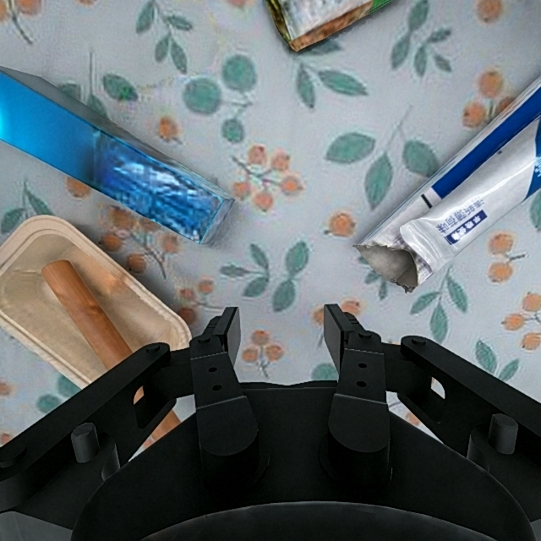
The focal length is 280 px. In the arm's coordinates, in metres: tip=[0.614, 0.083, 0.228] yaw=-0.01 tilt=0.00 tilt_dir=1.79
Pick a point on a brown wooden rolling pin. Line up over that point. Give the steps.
Brown wooden rolling pin: pixel (84, 309)
Going straight down, the gripper lands at: (278, 270)
Error right in the picture ≈ -0.181 m
Error up in the picture ≈ -0.023 m
Picture right, in the arm's axes = (cos(yaw), sin(yaw)) = (cos(-0.01), sin(-0.01)) = (1.000, -0.010)
Picture up, in the arm's axes = (-sin(yaw), cos(yaw)) = (0.010, 1.000)
Move = error right × picture right + error up × picture up = -0.181 × (1.000, -0.010) + (-0.023) × (0.010, 1.000) = (-0.181, -0.021) m
Goal = tip + move = (0.614, 0.083) + (-0.181, -0.021) = (0.433, 0.062) m
Length of the move = √((-0.181)² + (-0.021)²) = 0.182 m
Lined up already (within 0.02 m)? 0.182 ≥ 0.02, so no
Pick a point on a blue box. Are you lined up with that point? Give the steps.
Blue box: pixel (148, 191)
Going straight down, the gripper lands at: (278, 270)
Error right in the picture ≈ -0.104 m
Error up in the picture ≈ 0.080 m
Picture right, in the arm's axes = (cos(yaw), sin(yaw)) = (cos(-0.01), sin(-0.01)) = (1.000, -0.010)
Picture up, in the arm's axes = (-sin(yaw), cos(yaw)) = (0.010, 1.000)
Move = error right × picture right + error up × picture up = -0.104 × (1.000, -0.010) + 0.080 × (0.010, 1.000) = (-0.103, 0.081) m
Goal = tip + move = (0.614, 0.083) + (-0.103, 0.081) = (0.511, 0.164) m
Length of the move = √((-0.103)² + 0.081²) = 0.131 m
Lined up (within 0.02 m)? 0.131 ≥ 0.02, so no
